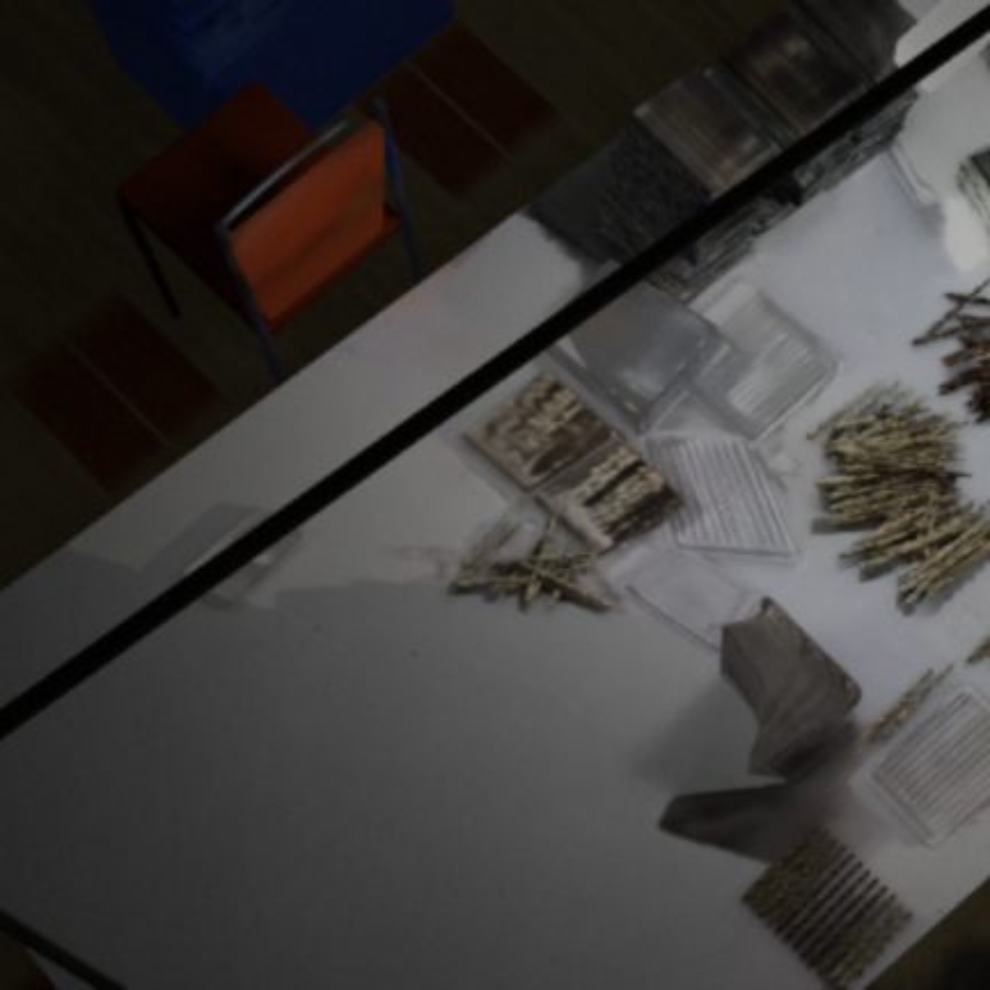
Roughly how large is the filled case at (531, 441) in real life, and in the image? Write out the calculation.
True size ≈ 16.7 cm
Endpoints: (492, 472), (582, 402)
Apparent size = √((582 - 492)² + (472 - 402)²) = 114 px
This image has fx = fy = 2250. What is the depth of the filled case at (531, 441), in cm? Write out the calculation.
Distance from the camera = focal length × true size / apparent size = 2250 × 16.7 / 114 = 329.6 cm
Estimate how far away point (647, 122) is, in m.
3.168
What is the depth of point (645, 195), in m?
3.296
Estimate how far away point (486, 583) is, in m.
3.251
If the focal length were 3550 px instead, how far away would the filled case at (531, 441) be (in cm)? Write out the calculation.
Distance from the camera = focal length × true size / apparent size = 3550 × 16.7 / 114 = 520.0 cm
